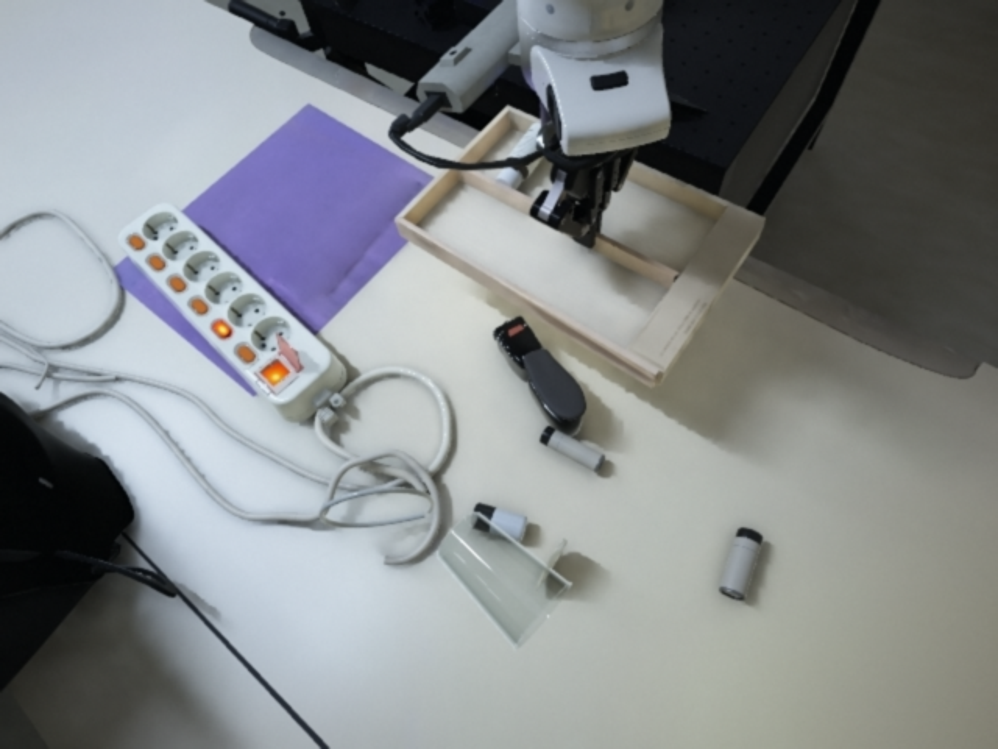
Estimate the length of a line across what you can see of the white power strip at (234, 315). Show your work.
Physical size ≈ 7.7 cm
Edges: (209, 341), (263, 287)
Apparent size = sqrt((263 - 209)^2 + (341 - 287)^2) = 76 px
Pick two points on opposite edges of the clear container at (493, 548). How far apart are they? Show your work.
Physical size ≈ 11.2 cm
Edges: (463, 518), (554, 609)
Apparent size = sqrt((554 - 463)^2 + (609 - 518)^2) = 129 px
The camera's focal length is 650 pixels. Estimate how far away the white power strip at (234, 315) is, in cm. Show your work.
Depth = focal length * physical size / apparent size = 650 * 7.7 / 76 = 65.9 cm
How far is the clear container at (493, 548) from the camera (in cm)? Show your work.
Depth = focal length * physical size / apparent size = 650 * 11.2 / 129 = 56.4 cm
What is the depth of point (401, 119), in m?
0.433
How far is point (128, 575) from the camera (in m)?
0.518
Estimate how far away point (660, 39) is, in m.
0.382
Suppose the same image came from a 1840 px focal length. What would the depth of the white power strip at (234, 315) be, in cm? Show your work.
Depth = focal length * physical size / apparent size = 1840 * 7.7 / 76 = 186.4 cm
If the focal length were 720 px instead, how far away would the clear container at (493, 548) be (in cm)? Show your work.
Depth = focal length * physical size / apparent size = 720 * 11.2 / 129 = 62.5 cm
